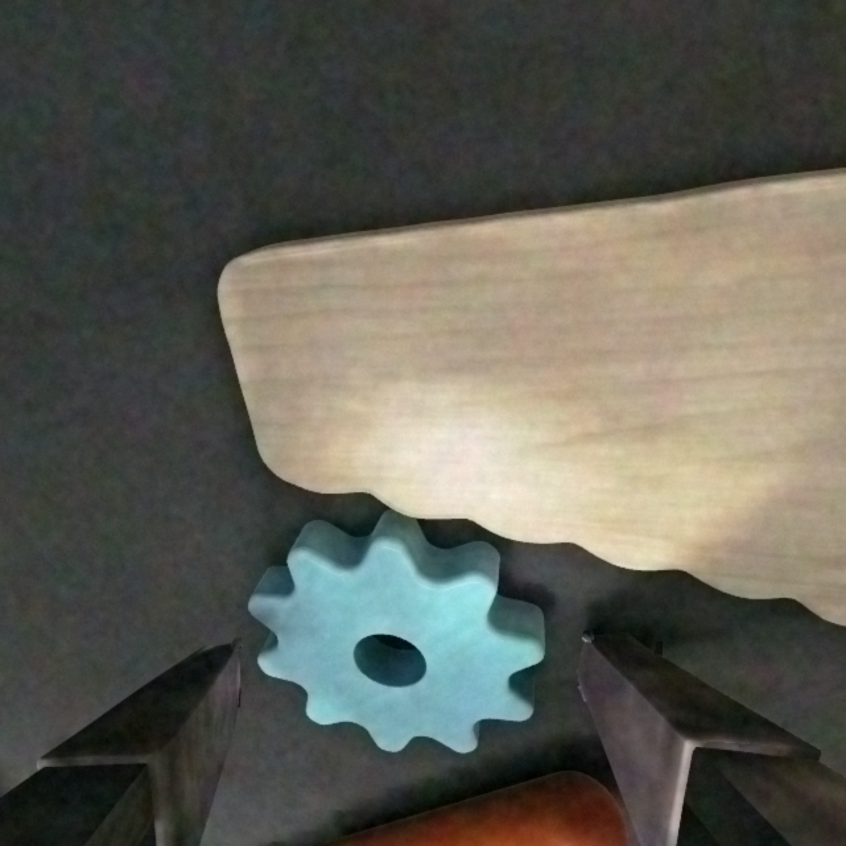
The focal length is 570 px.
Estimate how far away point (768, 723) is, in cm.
6.9
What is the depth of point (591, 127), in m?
0.065
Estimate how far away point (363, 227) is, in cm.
7.5
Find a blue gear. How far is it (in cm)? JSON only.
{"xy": [424, 688], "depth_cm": 10.2}
